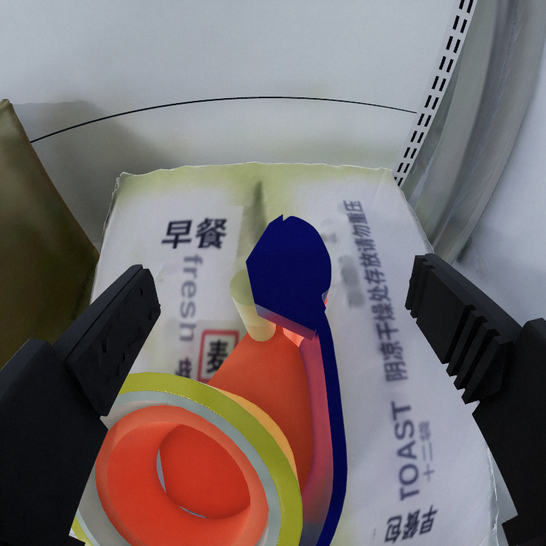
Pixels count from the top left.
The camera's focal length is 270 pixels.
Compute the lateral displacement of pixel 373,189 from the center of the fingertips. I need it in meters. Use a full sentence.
The horizontal offset in the image from the tool tip to pixel 373,189 is 0.091 m right.
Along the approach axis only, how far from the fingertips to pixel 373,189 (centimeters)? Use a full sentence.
To be level with pixel 373,189, the gripper must still advance 18.7 cm.
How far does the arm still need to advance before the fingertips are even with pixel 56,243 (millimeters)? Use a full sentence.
Ignoring sideways offset, pixel 56,243 is ahead of the fingertips along the gripper's axis by 151 mm.
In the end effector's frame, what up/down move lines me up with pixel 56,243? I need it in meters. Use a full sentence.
For the arm to point straight at pixel 56,243, its up/down shift in gripper coordinates is 0.038 m down.
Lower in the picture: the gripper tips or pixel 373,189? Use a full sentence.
In the picture, the gripper tips appear lower than pixel 373,189.
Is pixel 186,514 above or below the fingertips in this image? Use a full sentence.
In the image, pixel 186,514 is below the fingertips.
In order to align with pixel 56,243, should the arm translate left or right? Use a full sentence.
To reach pixel 56,243, the hand has to go left.
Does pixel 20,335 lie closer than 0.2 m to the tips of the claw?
no
